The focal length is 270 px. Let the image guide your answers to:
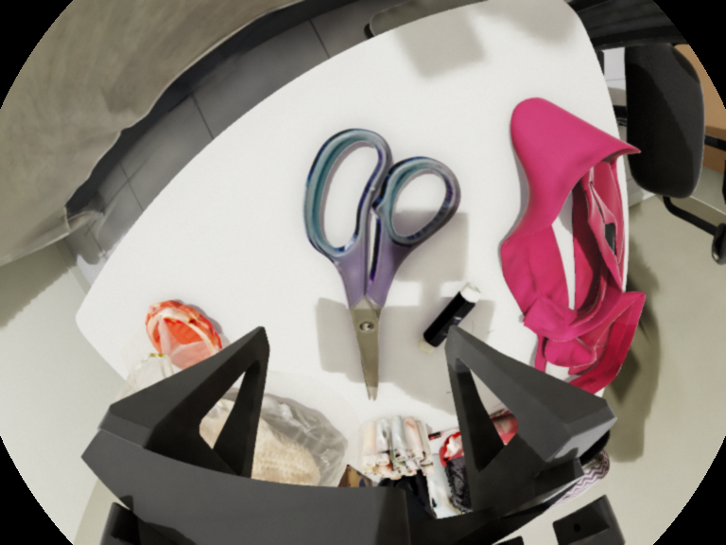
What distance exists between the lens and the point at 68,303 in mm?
879

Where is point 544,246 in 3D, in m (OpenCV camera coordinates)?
(0.128, -0.018, 0.164)

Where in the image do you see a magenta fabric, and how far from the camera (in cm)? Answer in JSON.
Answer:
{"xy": [565, 150], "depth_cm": 11.1}

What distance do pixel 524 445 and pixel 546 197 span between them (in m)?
0.12

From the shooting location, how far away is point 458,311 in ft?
0.58

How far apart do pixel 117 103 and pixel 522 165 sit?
29.29 inches

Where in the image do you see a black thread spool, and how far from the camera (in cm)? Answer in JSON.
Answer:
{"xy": [449, 317], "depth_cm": 18.2}

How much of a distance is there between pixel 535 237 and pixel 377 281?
114 mm

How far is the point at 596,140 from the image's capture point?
101mm

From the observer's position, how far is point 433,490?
0.883ft

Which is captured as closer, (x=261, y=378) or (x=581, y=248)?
(x=261, y=378)

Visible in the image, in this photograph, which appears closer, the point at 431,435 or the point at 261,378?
the point at 261,378

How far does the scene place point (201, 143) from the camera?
30.29 inches

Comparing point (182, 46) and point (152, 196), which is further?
point (152, 196)

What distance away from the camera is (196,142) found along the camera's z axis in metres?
0.77

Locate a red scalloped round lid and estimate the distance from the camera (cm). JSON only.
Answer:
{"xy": [198, 330], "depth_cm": 18.4}

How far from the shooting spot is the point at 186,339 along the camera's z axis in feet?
0.68

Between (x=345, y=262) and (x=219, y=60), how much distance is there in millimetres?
866

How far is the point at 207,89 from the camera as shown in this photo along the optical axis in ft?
2.22

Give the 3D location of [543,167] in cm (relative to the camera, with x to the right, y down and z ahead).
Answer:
(9.8, -5.7, 11.9)
